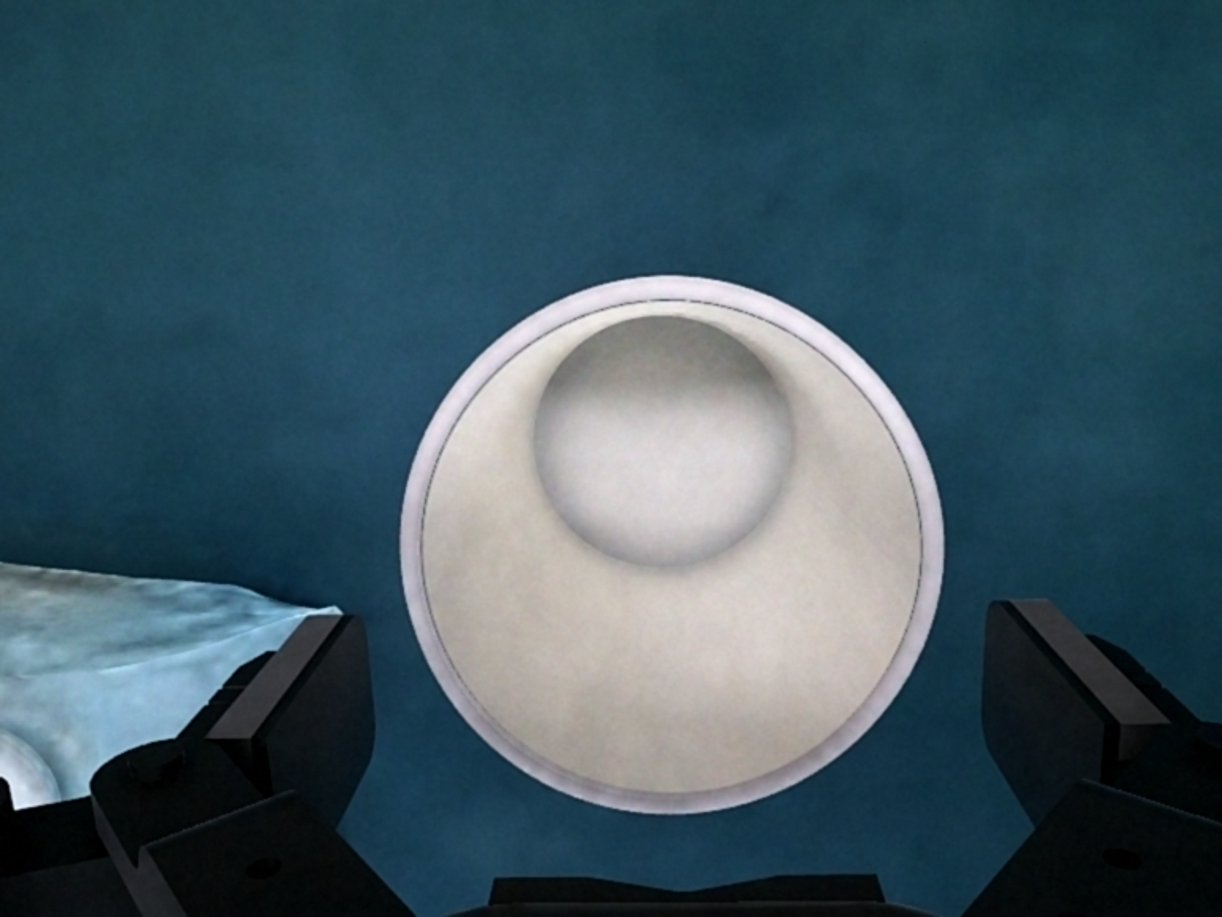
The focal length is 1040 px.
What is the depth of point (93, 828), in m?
0.10
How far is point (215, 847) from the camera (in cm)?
7.9
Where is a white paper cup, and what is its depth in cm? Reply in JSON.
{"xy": [619, 550], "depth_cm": 21.8}
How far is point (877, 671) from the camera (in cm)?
14.5
